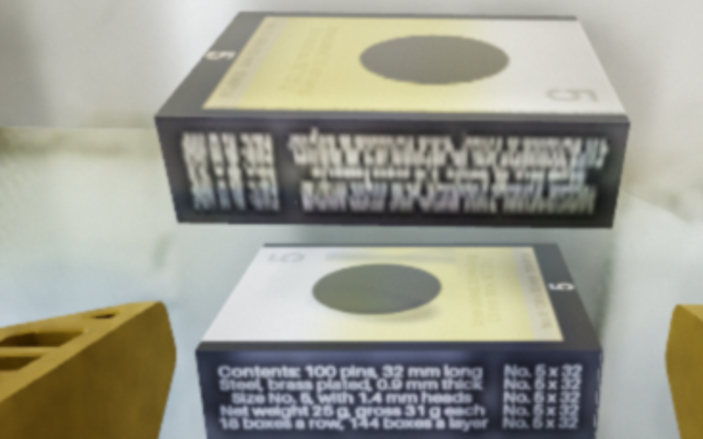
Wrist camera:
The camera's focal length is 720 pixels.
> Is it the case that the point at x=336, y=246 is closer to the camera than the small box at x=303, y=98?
no
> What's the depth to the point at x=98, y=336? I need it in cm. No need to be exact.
The camera is 12 cm from the point at x=98, y=336.
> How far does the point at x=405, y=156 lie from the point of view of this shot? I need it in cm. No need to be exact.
Roughly 10 cm.
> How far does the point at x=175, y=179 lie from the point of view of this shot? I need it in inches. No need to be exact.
Its depth is about 4 in.
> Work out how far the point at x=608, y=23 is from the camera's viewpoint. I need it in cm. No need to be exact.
It's 14 cm away.
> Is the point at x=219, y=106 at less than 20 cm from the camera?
yes
